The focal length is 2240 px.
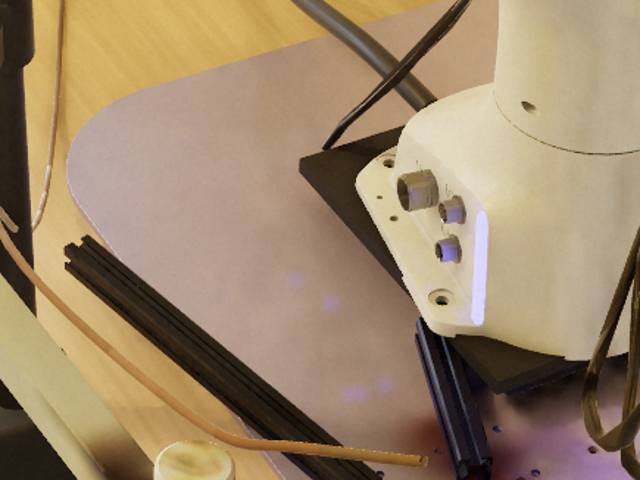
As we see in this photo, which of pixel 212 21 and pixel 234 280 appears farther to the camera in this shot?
pixel 212 21

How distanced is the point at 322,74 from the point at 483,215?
1.060 feet

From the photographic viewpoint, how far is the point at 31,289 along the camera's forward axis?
49.20 inches

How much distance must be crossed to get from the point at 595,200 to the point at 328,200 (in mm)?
224

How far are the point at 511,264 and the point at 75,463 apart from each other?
1.537 ft

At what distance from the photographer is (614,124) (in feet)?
4.01

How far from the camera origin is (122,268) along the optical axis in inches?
54.18

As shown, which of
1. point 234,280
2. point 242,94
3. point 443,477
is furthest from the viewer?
point 242,94

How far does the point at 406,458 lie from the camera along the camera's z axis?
2.375 feet

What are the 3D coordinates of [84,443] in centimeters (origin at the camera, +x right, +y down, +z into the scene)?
(-9.1, 7.9, 86.3)

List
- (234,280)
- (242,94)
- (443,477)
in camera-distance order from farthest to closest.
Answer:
(242,94)
(234,280)
(443,477)

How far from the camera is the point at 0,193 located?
1.20 m

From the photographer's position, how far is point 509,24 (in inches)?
48.00

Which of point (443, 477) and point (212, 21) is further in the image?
point (212, 21)

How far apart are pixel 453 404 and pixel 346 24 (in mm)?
327

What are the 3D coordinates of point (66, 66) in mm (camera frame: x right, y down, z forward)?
(-178, -122, 1578)

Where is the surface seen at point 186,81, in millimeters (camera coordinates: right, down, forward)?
(-93, -110, 1560)

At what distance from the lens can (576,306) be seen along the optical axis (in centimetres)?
129.7

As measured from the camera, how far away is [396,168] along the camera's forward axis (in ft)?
4.62

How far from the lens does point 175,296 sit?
4.555ft

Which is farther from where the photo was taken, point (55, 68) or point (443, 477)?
point (55, 68)

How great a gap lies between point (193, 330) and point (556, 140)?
253 mm

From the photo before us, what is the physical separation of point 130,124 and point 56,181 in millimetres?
73
